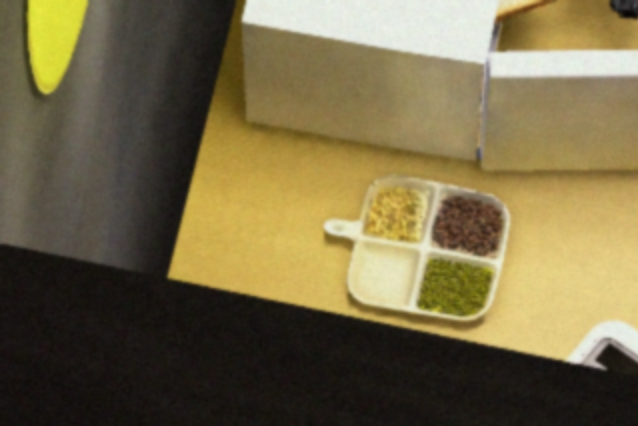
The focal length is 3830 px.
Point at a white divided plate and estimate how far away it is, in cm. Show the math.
Position in the image: (401, 233)
Edges: (324, 229), (502, 261)
Apparent size = √((502 - 324)² + (261 - 229)²) = 181 px
Physical size ≈ 20.3 cm
Distance = focal length · physical size / apparent size = 3830 · 20.3 / 181 = 429.6 cm
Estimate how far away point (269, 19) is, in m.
4.145
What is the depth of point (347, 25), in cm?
414.6
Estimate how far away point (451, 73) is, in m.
4.165
